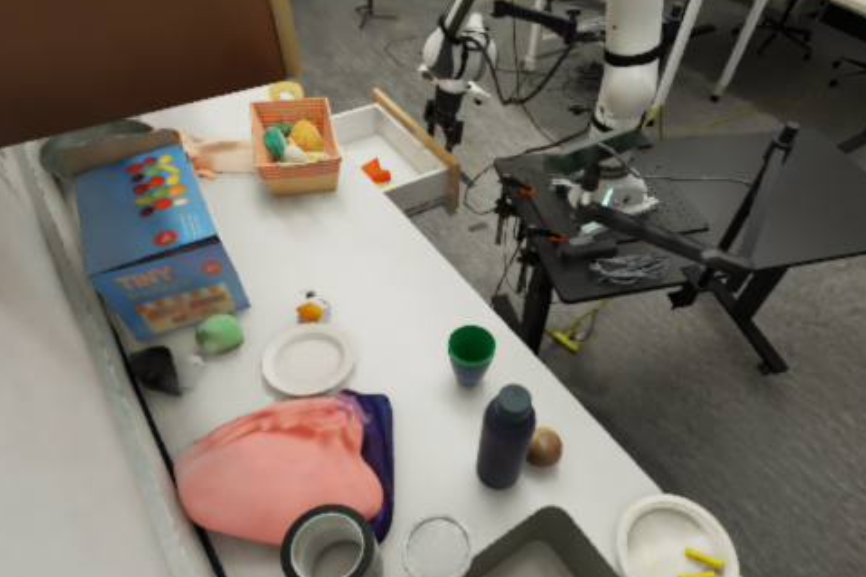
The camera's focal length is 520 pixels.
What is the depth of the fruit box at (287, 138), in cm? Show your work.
Physical size ≈ 18.2 cm
Opposite edges: (253, 143), (334, 133)
Apparent size = sqrt((334 - 253)^2 + (143 - 133)^2) = 82 px
Distance from the camera = focal length * physical size / apparent size = 520 * 18.2 / 82 = 115.4 cm
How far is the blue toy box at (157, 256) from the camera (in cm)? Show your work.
Physical size ≈ 36.3 cm
Opposite edges: (120, 137), (180, 329)
Apparent size = sqrt((180 - 120)^2 + (329 - 137)^2) = 201 px
Distance from the camera = focal length * physical size / apparent size = 520 * 36.3 / 201 = 93.9 cm
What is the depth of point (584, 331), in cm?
217.1
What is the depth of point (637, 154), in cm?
164.7
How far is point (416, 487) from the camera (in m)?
0.802
